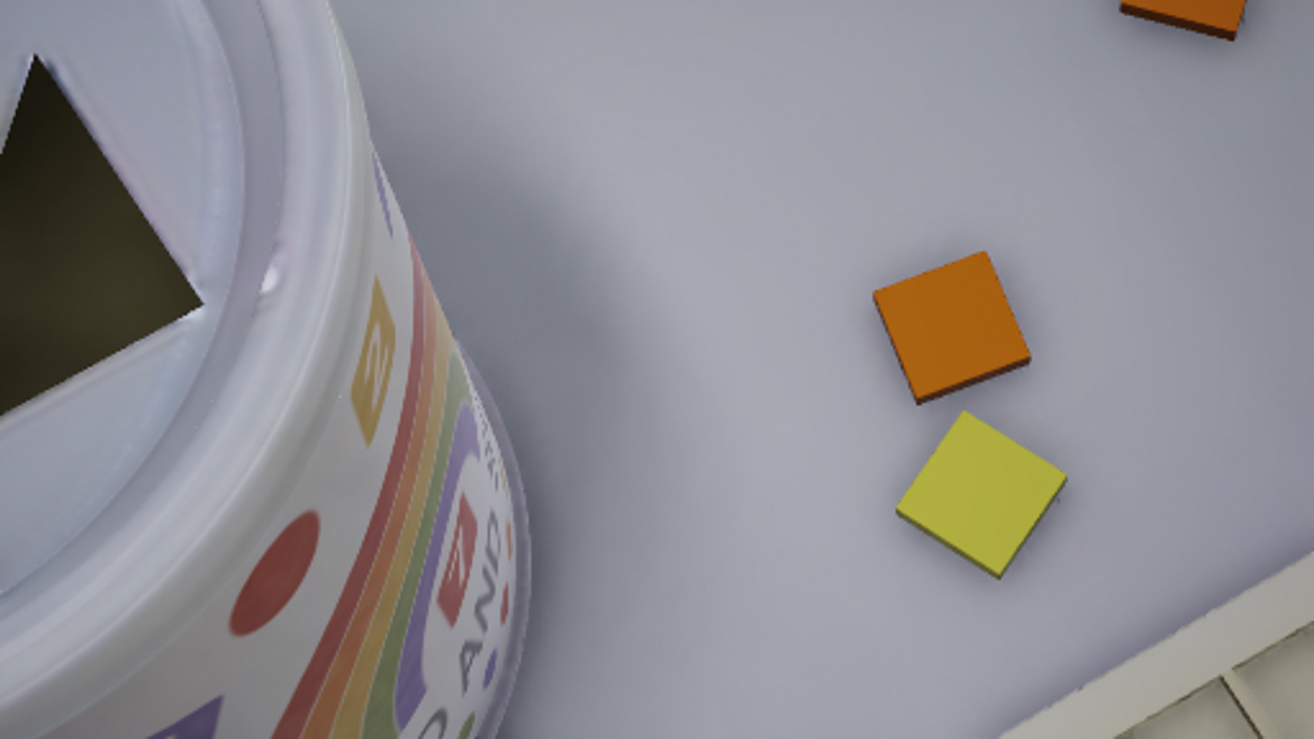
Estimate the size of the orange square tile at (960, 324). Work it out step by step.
True size ≈ 2.7 cm
Opposite edges: (893, 349), (1011, 305)
Apparent size = √((1011 - 893)² + (349 - 305)²) = 126 px
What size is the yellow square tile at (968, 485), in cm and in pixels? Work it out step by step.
True size ≈ 2.6 cm
Opposite edges: (929, 460), (1034, 529)
Apparent size = √((1034 - 929)² + (529 - 460)²) = 126 px
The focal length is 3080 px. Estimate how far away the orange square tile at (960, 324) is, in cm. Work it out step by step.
Depth = focal length · true size / apparent size = 3080 · 2.7 / 126 = 66.0 cm
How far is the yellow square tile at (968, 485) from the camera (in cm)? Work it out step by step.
Depth = focal length · true size / apparent size = 3080 · 2.6 / 126 = 63.6 cm
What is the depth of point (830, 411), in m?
0.652
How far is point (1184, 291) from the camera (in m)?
0.654
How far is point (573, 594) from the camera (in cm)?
64.4
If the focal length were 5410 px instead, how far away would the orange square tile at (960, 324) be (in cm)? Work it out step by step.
Depth = focal length · true size / apparent size = 5410 · 2.7 / 126 = 115.9 cm
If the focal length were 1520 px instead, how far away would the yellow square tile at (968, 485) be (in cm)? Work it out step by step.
Depth = focal length · true size / apparent size = 1520 · 2.6 / 126 = 31.4 cm
